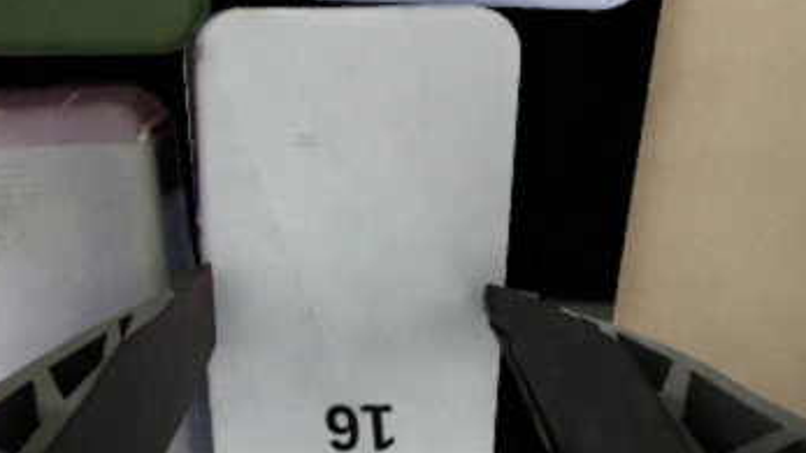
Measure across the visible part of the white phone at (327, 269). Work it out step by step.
True size ~ 5.7 cm
Edge pixels: (211, 269), (506, 269)
Size in the image = 506 - 211 = 295 px
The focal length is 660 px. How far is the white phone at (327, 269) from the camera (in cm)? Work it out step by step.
Depth = focal length * true size / size in the image = 660 * 5.7 / 295 = 12.8 cm
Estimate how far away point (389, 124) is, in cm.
11.8
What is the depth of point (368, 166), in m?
0.120
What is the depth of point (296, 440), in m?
0.138
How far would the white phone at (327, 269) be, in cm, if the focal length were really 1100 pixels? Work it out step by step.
Depth = focal length * true size / size in the image = 1100 * 5.7 / 295 = 21.3 cm
